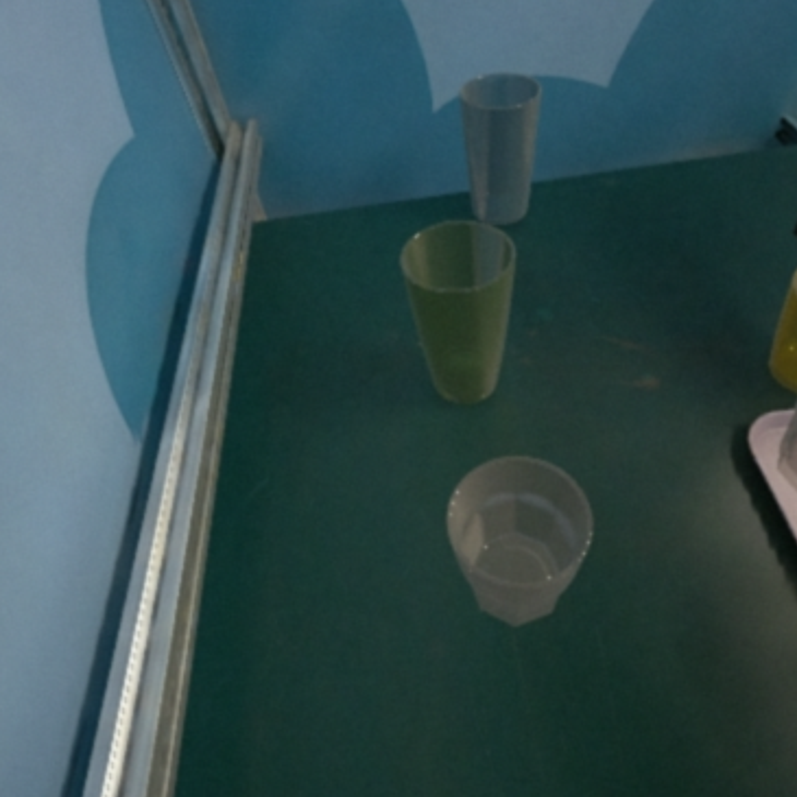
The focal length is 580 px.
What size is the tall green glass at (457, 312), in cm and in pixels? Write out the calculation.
Real size ~ 15.2 cm
Endpoints: (457, 221), (457, 403)
Apparent size = 403 - 221 = 182 px
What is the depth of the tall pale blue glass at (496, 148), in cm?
61.4
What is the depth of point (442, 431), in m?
0.492
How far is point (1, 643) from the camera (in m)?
0.256
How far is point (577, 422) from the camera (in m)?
0.488
